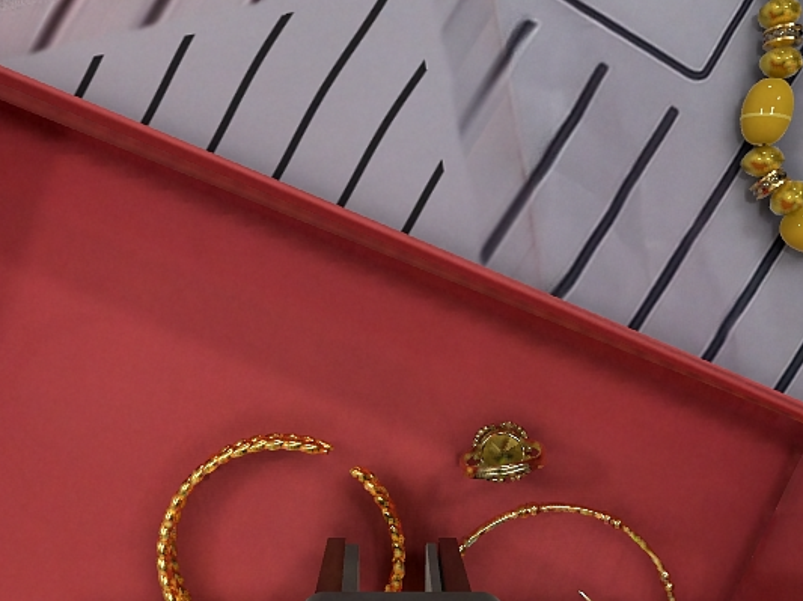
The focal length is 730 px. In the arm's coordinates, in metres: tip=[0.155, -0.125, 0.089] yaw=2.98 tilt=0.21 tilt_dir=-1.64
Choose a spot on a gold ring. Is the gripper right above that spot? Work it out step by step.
Gold ring: pixel (496, 449)
Spot straight below the gripper: (392, 546)
Error right in the picture ≈ 0.024 m
Error up in the picture ≈ 0.026 m
Picture right, in the arm's axes = (cos(yaw), sin(yaw)) = (cos(2.98), sin(2.98)) = (-0.987, 0.161)
Picture up, in the arm's axes = (-sin(yaw), cos(yaw)) = (-0.161, -0.987)
Move = error right × picture right + error up × picture up = 0.024 × (-0.987, 0.161) + 0.026 × (-0.161, -0.987) = (-0.028, -0.022) m
New position = tip + move = (0.155, -0.125) + (-0.028, -0.022) = (0.127, -0.147) m
Length of the move = √((-0.028)² + (-0.022)²) = 0.036 m
Lined up (within 0.02 m)? 0.036 ≥ 0.02, so no
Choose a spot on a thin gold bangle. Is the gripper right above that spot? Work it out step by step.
Thin gold bangle: pixel (665, 582)
Spot straight below the gripper: (392, 546)
Error right in the picture ≈ 0.066 m
Error up in the picture ≈ -0.006 m
Picture right, in the arm's axes = (cos(yaw), sin(yaw)) = (cos(2.98), sin(2.98)) = (-0.987, 0.161)
Picture up, in the arm's axes = (-sin(yaw), cos(yaw)) = (-0.161, -0.987)
Move = error right × picture right + error up × picture up = 0.066 × (-0.987, 0.161) + (-0.006) × (-0.161, -0.987) = (-0.064, 0.017) m
New position = tip + move = (0.155, -0.125) + (-0.064, 0.017) = (0.091, -0.108) m
Length of the move = √((-0.064)² + 0.017²) = 0.066 m
Lined up (within 0.02 m)? 0.066 ≥ 0.02, so no
